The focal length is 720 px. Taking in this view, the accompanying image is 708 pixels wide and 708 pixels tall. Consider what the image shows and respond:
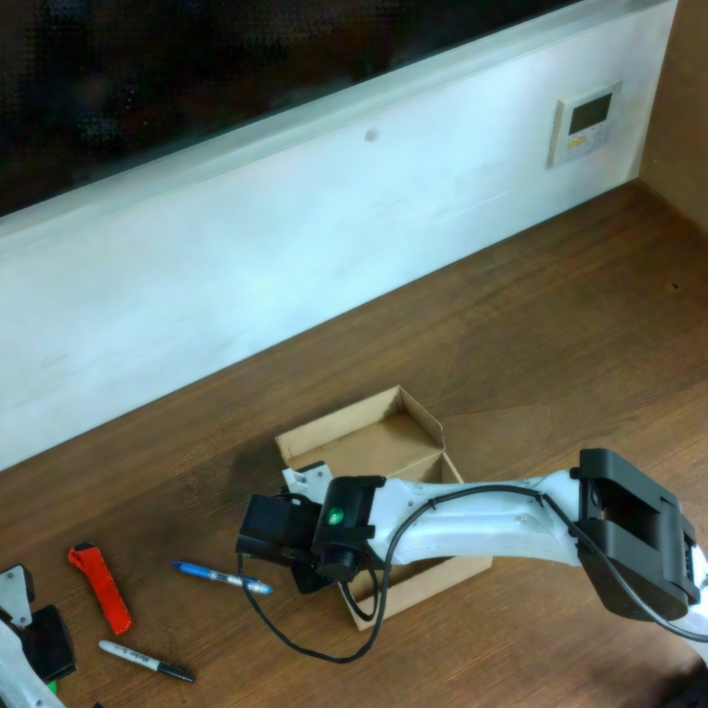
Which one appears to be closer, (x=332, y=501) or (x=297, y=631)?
(x=332, y=501)

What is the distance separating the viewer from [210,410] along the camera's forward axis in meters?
1.143

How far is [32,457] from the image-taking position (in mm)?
1110

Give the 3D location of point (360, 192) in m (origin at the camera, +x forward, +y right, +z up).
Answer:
(1.075, 0.009, 0.239)

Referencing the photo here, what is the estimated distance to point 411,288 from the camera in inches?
50.23

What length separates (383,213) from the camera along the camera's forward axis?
3.708 feet

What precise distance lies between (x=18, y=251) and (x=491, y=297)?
29.36 inches

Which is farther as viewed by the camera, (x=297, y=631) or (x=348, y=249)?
(x=348, y=249)

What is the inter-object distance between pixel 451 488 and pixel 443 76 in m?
0.656

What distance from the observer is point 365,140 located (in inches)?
39.83

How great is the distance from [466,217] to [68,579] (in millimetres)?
834

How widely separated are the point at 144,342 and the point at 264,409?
0.210 metres

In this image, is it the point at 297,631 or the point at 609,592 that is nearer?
the point at 609,592

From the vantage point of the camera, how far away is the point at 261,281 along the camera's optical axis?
3.610 feet

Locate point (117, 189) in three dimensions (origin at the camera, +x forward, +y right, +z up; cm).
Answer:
(90.4, -29.5, 20.6)

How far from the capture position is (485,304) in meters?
1.242

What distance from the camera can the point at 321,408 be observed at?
1.131 metres
